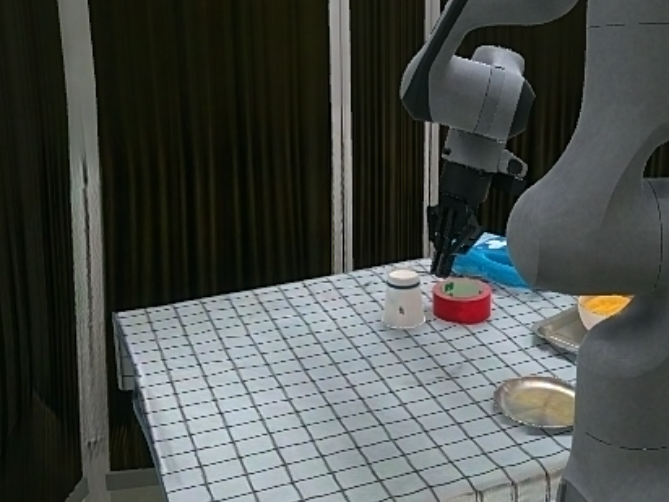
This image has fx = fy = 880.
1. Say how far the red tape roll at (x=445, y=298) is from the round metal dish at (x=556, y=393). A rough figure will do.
0.3 metres.
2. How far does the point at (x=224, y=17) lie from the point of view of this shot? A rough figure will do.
1.7 metres.
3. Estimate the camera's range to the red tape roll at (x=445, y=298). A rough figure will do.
1.4 metres.
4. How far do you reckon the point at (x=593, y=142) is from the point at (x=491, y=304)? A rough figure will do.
0.7 metres.
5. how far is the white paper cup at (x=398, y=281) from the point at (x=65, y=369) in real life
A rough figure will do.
0.8 metres.
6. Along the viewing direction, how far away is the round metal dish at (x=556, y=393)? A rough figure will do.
1.2 metres.
